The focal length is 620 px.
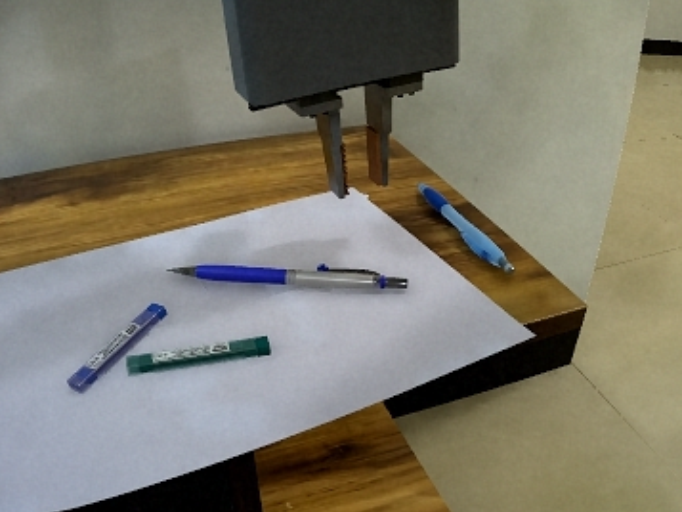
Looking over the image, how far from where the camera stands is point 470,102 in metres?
0.67

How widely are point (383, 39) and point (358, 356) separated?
0.580 ft

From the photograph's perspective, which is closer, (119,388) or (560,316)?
(119,388)

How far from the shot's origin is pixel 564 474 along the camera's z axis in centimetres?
78.0

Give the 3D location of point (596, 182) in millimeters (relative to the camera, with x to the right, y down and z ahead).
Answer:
(349, -101, 799)

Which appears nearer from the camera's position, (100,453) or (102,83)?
(100,453)

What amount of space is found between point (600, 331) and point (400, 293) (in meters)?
0.81

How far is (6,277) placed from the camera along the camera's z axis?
0.38 m

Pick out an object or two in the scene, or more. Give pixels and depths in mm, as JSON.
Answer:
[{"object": "green lead refill tube", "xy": [134, 362], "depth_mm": 307}]

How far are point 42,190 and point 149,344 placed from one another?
0.26 meters

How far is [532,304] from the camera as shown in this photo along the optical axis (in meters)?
0.37

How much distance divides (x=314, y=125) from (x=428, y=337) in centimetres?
34.2

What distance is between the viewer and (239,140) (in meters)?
0.59

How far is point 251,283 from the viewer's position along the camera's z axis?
37.9cm

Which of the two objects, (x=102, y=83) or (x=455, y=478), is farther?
(x=455, y=478)

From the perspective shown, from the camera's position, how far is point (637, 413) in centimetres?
87.3

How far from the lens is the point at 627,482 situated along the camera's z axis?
29.92 inches

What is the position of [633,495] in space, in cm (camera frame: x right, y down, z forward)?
(39.4, 32.7, 73.9)
